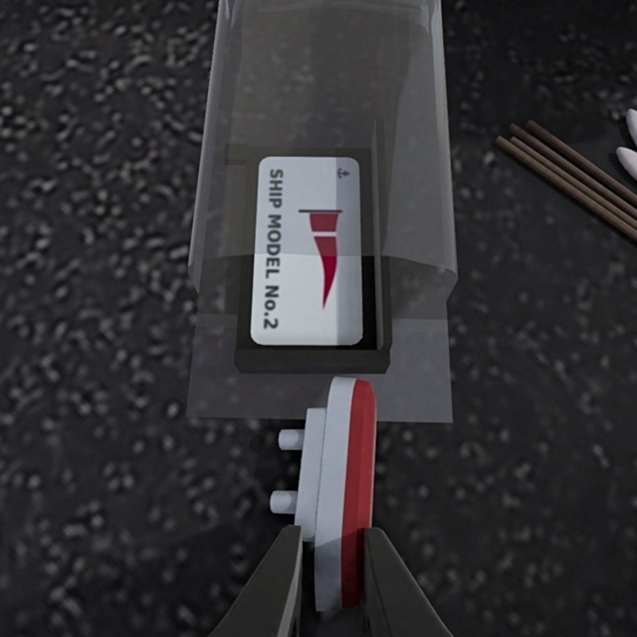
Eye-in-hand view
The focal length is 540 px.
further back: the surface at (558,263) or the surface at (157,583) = the surface at (558,263)
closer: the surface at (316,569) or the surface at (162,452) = the surface at (316,569)
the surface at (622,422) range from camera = 12.5 cm
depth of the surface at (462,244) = 14.1 cm
